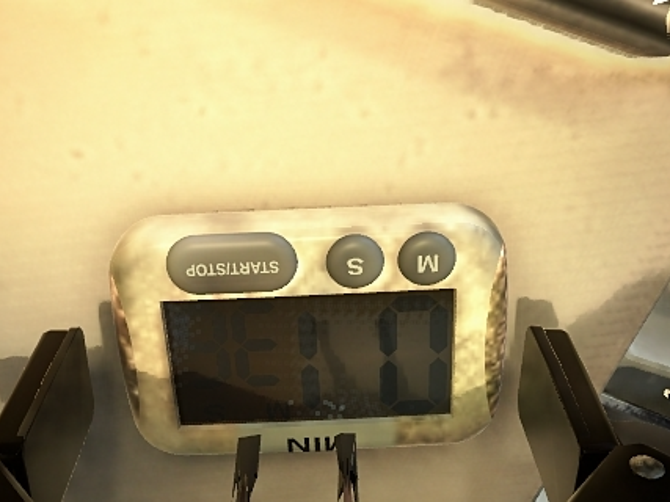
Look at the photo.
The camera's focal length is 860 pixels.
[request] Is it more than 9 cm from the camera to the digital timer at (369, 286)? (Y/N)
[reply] Y
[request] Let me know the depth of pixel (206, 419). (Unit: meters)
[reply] 0.198 m
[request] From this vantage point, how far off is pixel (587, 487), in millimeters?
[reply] 121 mm
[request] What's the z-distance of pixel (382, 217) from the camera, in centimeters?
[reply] 17.8 cm
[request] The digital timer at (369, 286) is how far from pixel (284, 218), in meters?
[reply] 0.023 m
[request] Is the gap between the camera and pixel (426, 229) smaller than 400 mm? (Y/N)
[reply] Y
